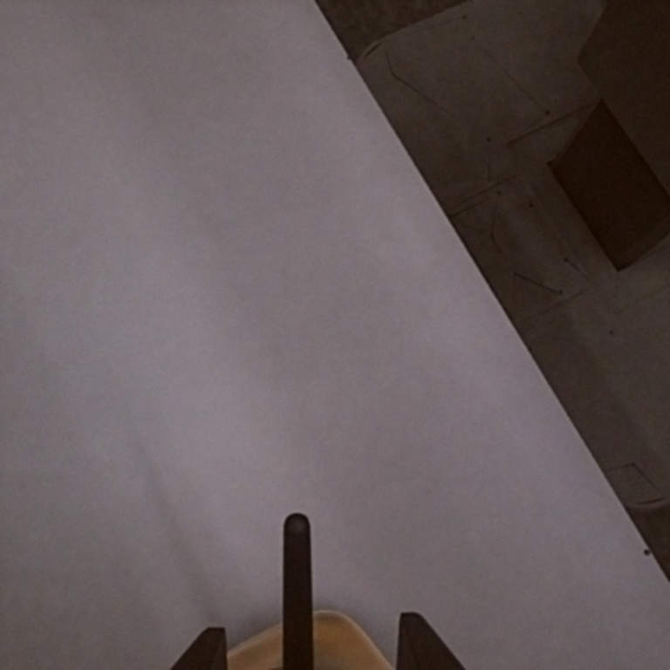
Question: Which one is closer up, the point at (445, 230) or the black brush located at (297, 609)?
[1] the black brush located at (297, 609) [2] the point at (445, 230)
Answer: [1] the black brush located at (297, 609)

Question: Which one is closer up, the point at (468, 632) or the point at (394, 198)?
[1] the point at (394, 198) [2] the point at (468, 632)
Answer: [2] the point at (468, 632)

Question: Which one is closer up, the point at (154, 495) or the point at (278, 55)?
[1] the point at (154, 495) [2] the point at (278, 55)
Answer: [1] the point at (154, 495)

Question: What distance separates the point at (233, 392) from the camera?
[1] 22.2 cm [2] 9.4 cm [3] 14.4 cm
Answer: [1] 22.2 cm

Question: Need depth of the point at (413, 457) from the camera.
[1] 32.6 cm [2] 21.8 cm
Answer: [2] 21.8 cm

